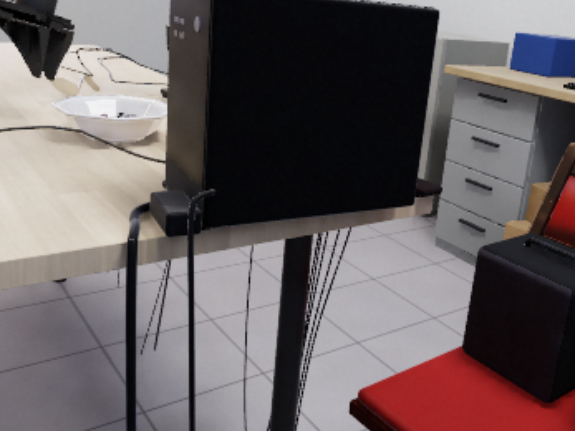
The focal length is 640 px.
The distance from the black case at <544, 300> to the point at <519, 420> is 16.8 cm.
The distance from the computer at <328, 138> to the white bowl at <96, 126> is 41.0 cm.
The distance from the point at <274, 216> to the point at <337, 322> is 137.6 cm.
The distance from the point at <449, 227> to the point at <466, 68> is 65.3 cm.
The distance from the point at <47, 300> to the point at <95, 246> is 155.6 cm.
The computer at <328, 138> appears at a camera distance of 71.2 cm.
